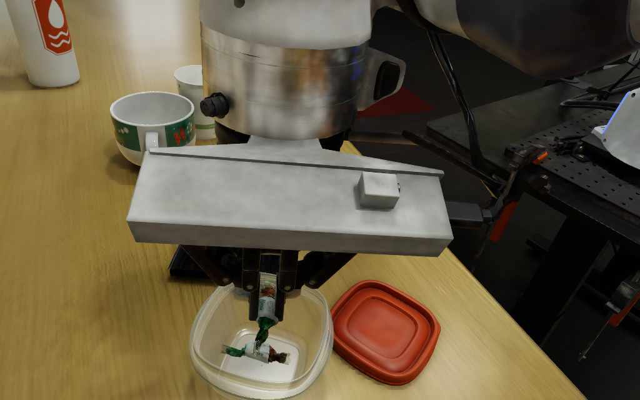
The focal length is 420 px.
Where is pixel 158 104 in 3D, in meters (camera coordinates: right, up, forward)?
(-0.265, 0.156, 0.689)

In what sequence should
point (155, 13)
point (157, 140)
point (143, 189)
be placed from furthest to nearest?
point (155, 13) → point (157, 140) → point (143, 189)

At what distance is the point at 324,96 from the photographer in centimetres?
20.1

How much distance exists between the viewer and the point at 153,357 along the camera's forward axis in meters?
0.41

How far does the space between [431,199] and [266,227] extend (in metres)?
0.07

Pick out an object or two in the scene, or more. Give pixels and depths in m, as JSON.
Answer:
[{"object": "wrapped sweet", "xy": [267, 316], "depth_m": 0.335}, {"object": "red lunchbox lid", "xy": [387, 320], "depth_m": 0.468}, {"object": "white water bottle", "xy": [47, 44], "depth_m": 0.790}]

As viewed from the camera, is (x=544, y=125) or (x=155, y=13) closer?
(x=544, y=125)

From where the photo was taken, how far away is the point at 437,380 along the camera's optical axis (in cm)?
42.4

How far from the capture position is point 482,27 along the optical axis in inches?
6.85

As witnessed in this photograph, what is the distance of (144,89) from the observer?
0.88 metres

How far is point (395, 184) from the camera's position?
0.581ft

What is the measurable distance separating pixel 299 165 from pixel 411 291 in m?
0.37

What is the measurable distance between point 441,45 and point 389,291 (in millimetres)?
299

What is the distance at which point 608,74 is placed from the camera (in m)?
1.16

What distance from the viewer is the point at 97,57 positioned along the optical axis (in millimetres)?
994

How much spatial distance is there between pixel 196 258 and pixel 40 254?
32.0cm

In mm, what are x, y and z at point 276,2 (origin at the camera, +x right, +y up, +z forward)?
(-18, 82, 174)
